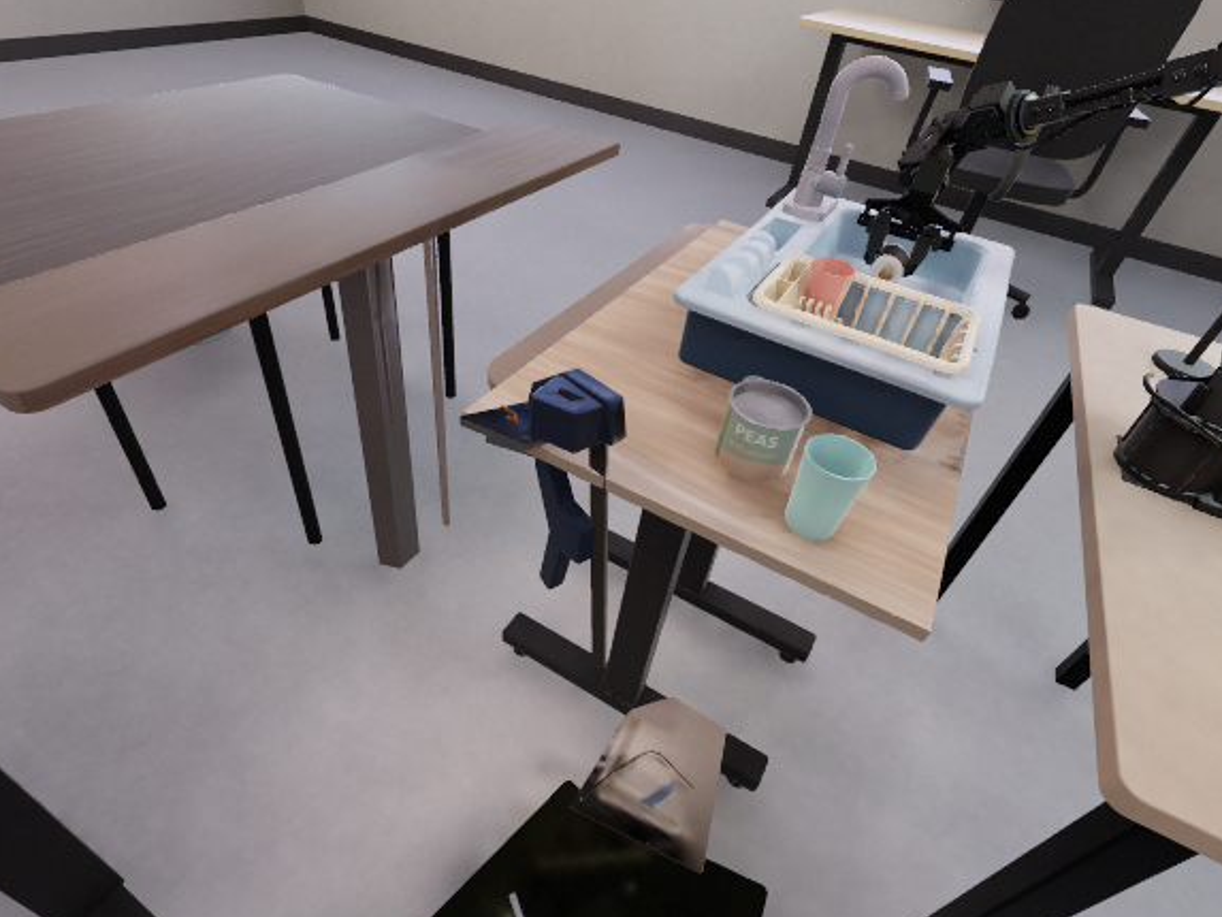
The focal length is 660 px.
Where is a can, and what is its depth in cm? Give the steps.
Position in the image: (745, 455)
Edge pixels: (718, 436), (792, 457)
Apparent size = sqrt((792 - 718)^2 + (457 - 436)^2) = 77 px
Physical size: about 6.0 cm
Depth = focal length * physical size / apparent size = 660 * 6.0 / 77 = 51.4 cm
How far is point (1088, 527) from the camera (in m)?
0.60
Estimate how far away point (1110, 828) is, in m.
0.46
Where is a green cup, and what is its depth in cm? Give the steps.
Position in the image: (832, 485)
Edge pixels: (793, 528), (852, 439)
Apparent size = sqrt((852 - 793)^2 + (528 - 439)^2) = 107 px
Physical size: about 7.8 cm
Depth = focal length * physical size / apparent size = 660 * 7.8 / 107 = 48.1 cm
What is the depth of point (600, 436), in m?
0.48
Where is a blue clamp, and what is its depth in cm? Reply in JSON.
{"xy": [576, 423], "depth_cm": 46.3}
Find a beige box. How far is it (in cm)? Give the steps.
Position in the image: (666, 809)
Edge pixels: (635, 840), (699, 713)
Apparent size = sqrt((699 - 635)^2 + (840 - 713)^2) = 142 px
Physical size: about 18.8 cm
Depth = focal length * physical size / apparent size = 660 * 18.8 / 142 = 87.4 cm
